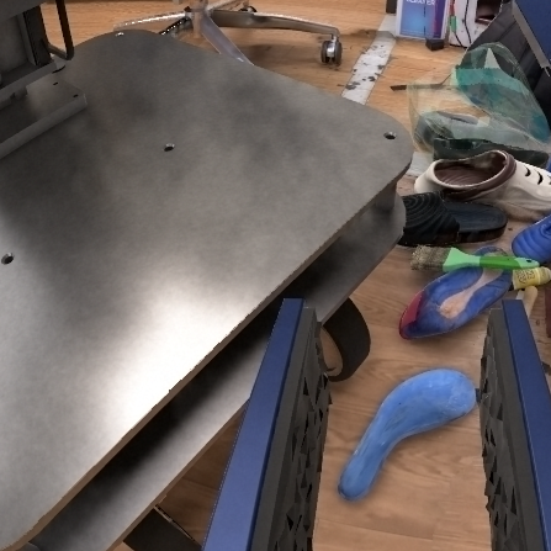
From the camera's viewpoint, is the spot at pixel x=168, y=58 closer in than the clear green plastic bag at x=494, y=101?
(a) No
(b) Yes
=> (b)
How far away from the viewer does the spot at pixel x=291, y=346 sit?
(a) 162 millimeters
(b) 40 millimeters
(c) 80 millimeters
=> (c)
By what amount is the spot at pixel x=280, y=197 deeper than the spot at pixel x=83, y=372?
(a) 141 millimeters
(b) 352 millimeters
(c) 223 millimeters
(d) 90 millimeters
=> (d)
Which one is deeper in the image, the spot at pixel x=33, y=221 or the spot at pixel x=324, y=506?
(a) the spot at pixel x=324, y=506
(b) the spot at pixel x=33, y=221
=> (a)
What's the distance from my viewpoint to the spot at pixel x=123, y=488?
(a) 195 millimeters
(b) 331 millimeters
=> (b)
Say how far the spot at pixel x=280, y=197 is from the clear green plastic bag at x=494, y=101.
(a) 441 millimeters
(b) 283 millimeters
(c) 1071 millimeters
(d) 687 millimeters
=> (d)
